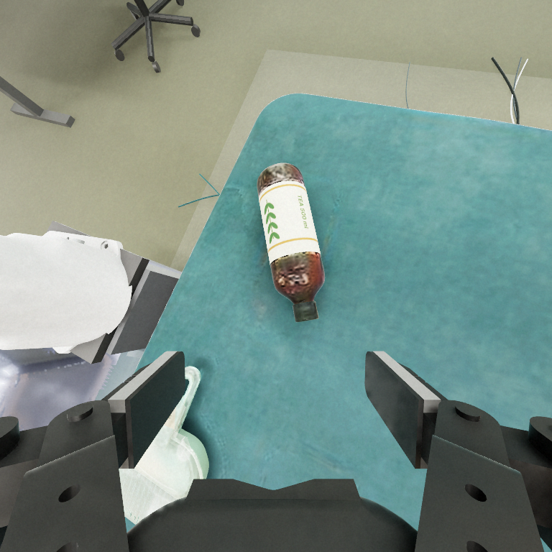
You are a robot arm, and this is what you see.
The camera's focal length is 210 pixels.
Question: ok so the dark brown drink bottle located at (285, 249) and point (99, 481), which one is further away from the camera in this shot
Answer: the dark brown drink bottle located at (285, 249)

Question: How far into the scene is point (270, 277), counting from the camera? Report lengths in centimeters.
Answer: roughly 30.6 centimeters

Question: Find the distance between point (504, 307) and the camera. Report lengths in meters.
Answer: roughly 0.252 meters

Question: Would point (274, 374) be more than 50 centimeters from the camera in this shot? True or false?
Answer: false

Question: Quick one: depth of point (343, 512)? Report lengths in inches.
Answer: roughly 1.4 inches

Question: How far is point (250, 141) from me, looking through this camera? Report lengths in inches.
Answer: roughly 13.9 inches

